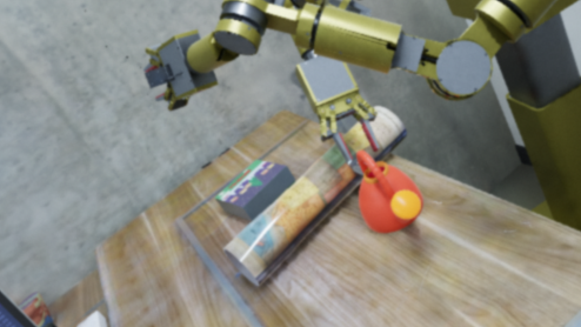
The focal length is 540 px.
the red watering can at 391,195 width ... 110 millimeters
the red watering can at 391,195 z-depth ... 997 millimeters
